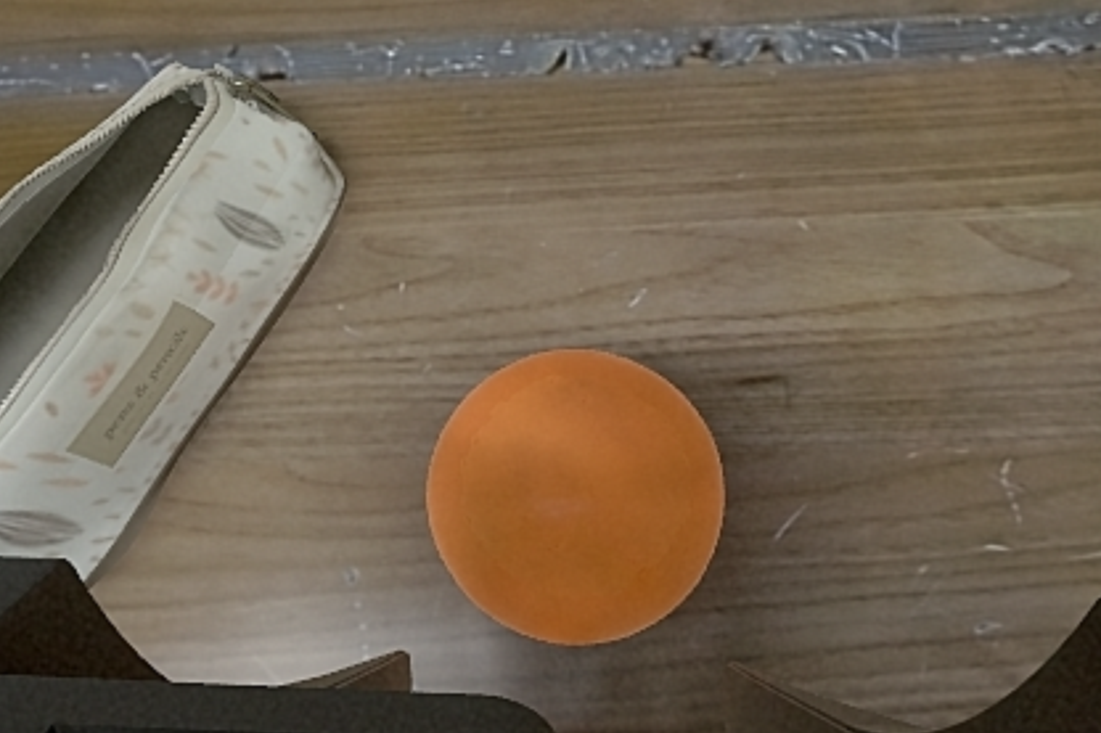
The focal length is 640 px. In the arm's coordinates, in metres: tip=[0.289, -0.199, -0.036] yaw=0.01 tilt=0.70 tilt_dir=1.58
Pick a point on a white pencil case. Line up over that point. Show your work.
White pencil case: pixel (59, 440)
Where the gripper would land: (565, 641)
Error right in the image ≈ -0.142 m
Error up in the image ≈ 0.051 m
Image right, in the arm's axes = (cos(yaw), sin(yaw)) = (cos(0.01), sin(0.01)) = (1.000, 0.010)
Image up, in the arm's axes = (-sin(yaw), cos(yaw)) = (-0.010, 1.000)
Move = error right × image right + error up × image up = -0.142 × (1.000, 0.010) + 0.051 × (-0.010, 1.000) = (-0.143, 0.050) m
Target = tip + move = (0.289, -0.199) + (-0.143, 0.050) = (0.146, -0.149) m
Length of the move = √((-0.143)² + 0.050²) = 0.151 m
Already lined up (within 0.02 m)? 0.151 ≥ 0.02, so no
